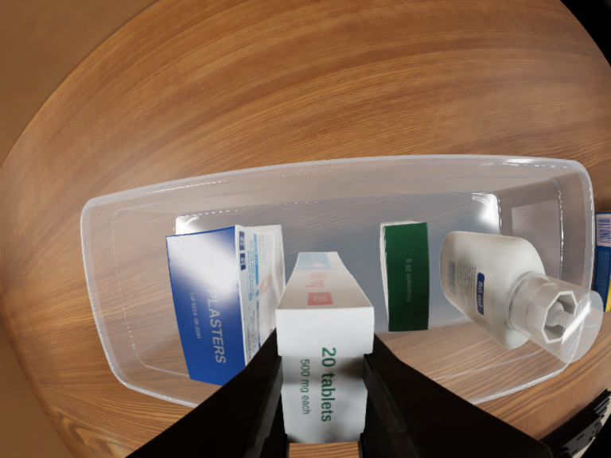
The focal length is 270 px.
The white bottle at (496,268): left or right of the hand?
right

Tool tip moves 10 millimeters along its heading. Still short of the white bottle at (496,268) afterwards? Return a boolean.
true

